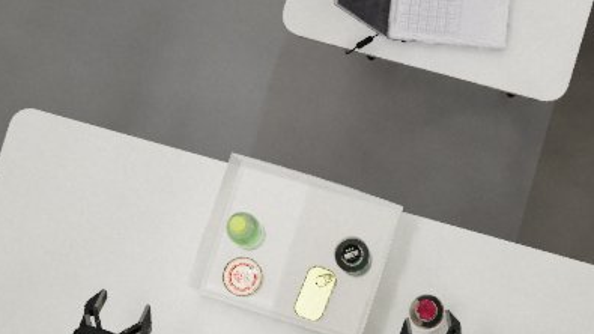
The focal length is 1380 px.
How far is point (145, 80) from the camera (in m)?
3.46
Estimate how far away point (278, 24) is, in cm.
347.7
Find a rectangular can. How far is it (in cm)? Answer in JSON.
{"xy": [312, 291], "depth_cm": 256.8}
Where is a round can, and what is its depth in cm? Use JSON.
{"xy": [247, 283], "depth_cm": 258.6}
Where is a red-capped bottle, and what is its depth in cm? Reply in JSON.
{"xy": [441, 313], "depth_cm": 252.6}
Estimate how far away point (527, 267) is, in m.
2.63
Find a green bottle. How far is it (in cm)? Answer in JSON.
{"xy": [250, 241], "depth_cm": 252.3}
